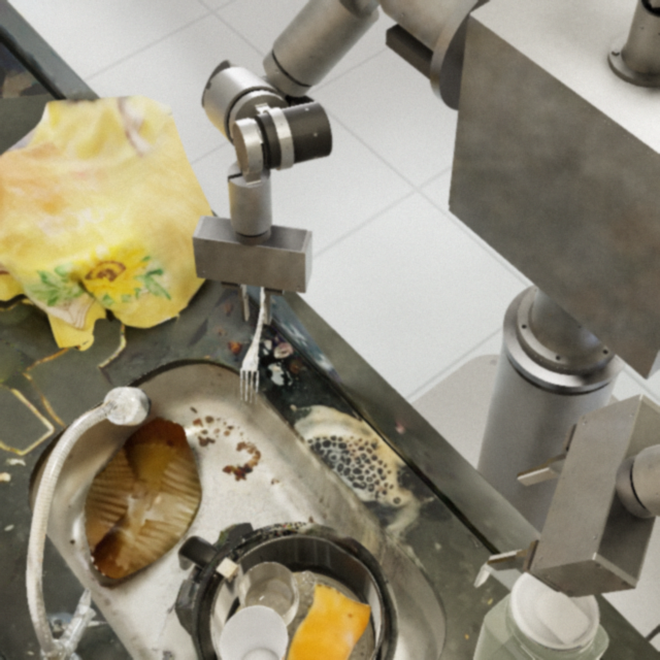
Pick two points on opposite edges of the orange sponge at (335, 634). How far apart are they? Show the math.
Physical size ≈ 7.2 cm
Edge pixels: (303, 620), (355, 643)
Size in the image = √((355 − 303)² + (643 − 620)²) = 57 px
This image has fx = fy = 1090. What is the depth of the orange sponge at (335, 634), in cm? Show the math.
Depth = focal length × physical size ÷ size in the image = 1090 × 7.2 ÷ 57 = 137.7 cm
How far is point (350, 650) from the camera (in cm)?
136.5
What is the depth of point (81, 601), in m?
1.214
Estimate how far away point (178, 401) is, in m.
1.595
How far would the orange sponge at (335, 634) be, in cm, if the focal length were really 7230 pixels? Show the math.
Depth = focal length × physical size ÷ size in the image = 7230 × 7.2 ÷ 57 = 913.3 cm
